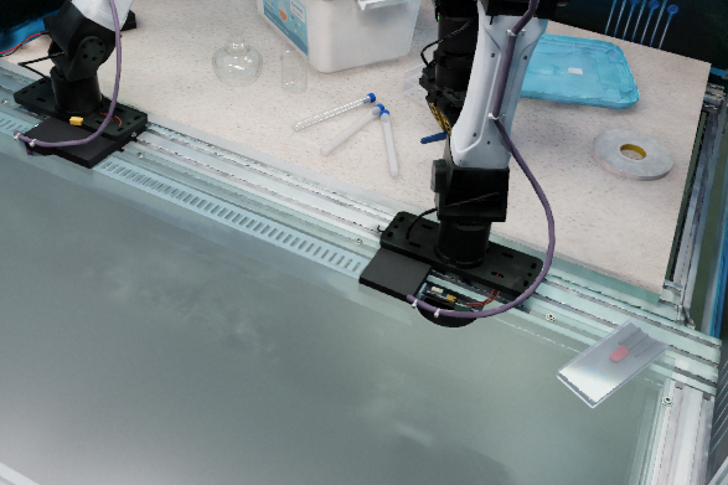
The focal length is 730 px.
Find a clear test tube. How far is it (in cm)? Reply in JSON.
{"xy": [297, 127], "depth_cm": 112.0}
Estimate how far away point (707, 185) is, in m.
1.210
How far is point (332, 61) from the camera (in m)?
1.250
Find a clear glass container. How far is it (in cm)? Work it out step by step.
Position in the image: (237, 58)
Endpoints: (224, 46), (251, 83)
Size in pixels = sqrt((251 - 224)^2 + (83 - 46)^2) = 46 px
True size ≈ 7.2 cm
Depth = focal length * true size / size in pixels = 730 * 7.2 / 46 = 114.3 cm
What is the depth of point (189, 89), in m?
1.195
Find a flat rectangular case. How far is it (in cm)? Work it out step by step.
Position in the image: (590, 366)
Endpoints: (597, 341), (628, 381)
Size in pixels = sqrt((628 - 597)^2 + (381 - 341)^2) = 51 px
True size ≈ 5.7 cm
Depth = focal length * true size / size in pixels = 730 * 5.7 / 51 = 81.6 cm
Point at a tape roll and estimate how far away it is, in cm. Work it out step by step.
Position in the image: (607, 143)
Endpoints: (593, 142), (672, 168)
Size in pixels = sqrt((672 - 593)^2 + (168 - 142)^2) = 83 px
True size ≈ 12.6 cm
Depth = focal length * true size / size in pixels = 730 * 12.6 / 83 = 110.8 cm
